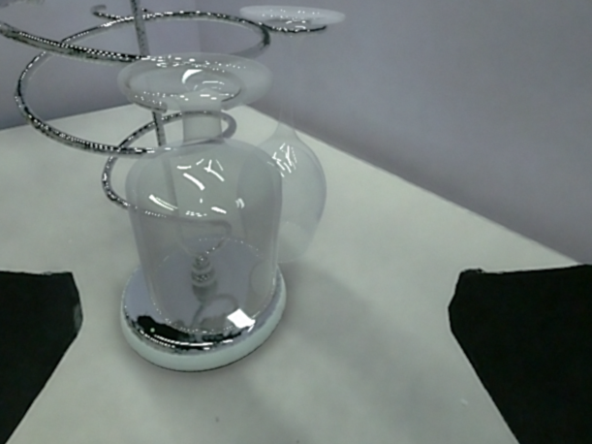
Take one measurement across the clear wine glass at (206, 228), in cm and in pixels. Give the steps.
Actual span ≈ 12.5 cm
Endpoints: (193, 52), (214, 334)
Apparent span = √((214 - 193)² + (334 - 52)²) = 283 px
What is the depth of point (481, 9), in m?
0.390
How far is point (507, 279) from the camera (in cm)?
6.3
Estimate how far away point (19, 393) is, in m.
0.065
